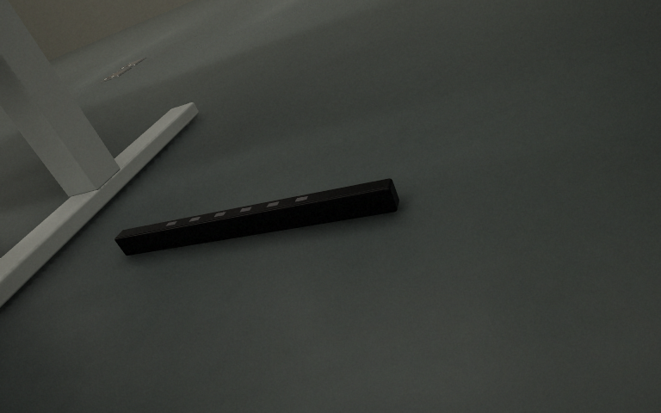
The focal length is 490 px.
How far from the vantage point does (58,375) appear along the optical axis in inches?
16.24

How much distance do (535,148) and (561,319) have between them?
0.198 metres

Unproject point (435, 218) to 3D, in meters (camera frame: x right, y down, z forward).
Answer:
(0.086, 0.009, 0.401)

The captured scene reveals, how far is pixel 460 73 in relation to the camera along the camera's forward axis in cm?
64.3

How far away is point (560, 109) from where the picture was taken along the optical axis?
1.547 ft

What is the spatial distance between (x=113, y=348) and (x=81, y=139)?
1.272 ft

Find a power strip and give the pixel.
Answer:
(205, 231)

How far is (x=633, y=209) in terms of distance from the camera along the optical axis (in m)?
0.328

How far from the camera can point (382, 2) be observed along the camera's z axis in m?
1.236

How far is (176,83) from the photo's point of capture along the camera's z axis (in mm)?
1353

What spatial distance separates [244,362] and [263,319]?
0.040 metres

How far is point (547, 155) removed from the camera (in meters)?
0.417

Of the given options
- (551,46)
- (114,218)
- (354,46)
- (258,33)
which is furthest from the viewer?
(258,33)

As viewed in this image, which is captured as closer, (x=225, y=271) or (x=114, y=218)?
(x=225, y=271)

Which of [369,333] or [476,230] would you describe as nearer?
[369,333]

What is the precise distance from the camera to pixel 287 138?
0.678 metres

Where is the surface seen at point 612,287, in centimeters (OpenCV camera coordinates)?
(16.2, 4.7, 28.3)

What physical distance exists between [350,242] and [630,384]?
228mm
